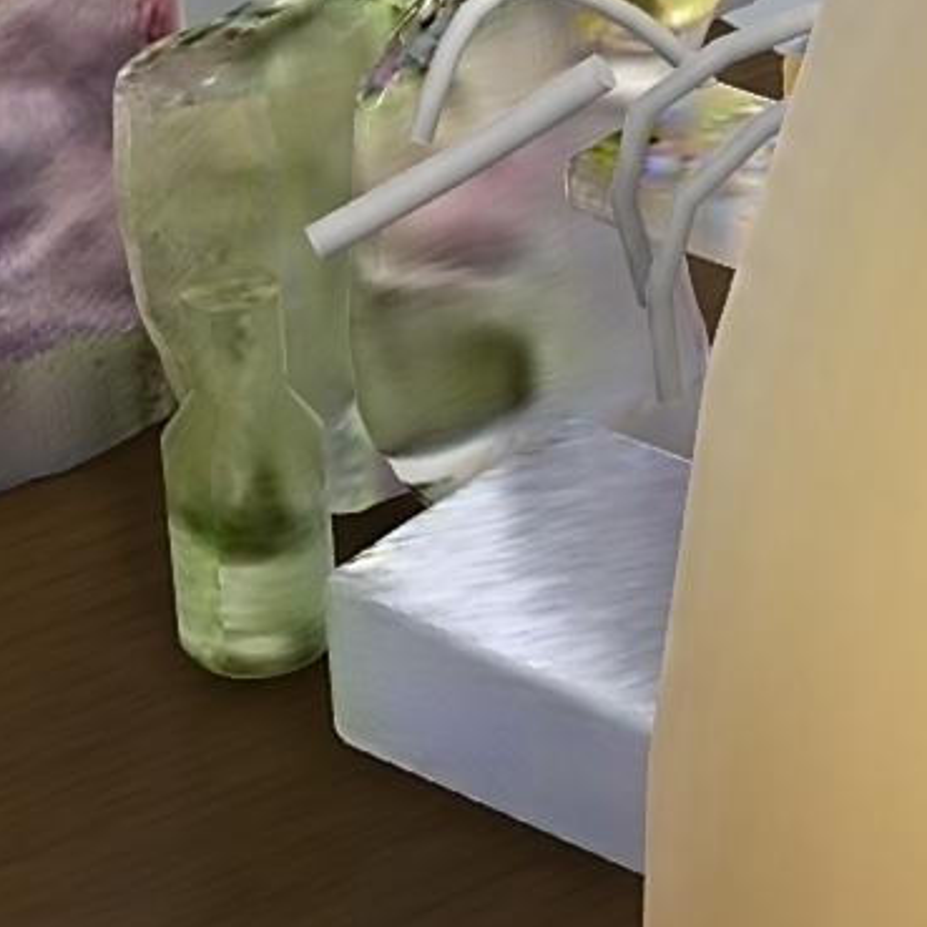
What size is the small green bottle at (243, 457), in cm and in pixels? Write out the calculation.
Real size ≈ 6.1 cm
Endpoints: (226, 264), (264, 678)
Size in pixels = sqrt((264 - 226)^2 + (678 - 264)^2) = 416 px
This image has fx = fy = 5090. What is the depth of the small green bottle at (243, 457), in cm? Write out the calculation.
Depth = focal length * real size / size in pixels = 5090 * 6.1 / 416 = 74.6 cm
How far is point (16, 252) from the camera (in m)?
0.764
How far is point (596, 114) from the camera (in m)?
0.716
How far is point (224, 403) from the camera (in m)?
0.710
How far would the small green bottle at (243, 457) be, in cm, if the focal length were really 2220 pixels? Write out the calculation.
Depth = focal length * real size / size in pixels = 2220 * 6.1 / 416 = 32.6 cm
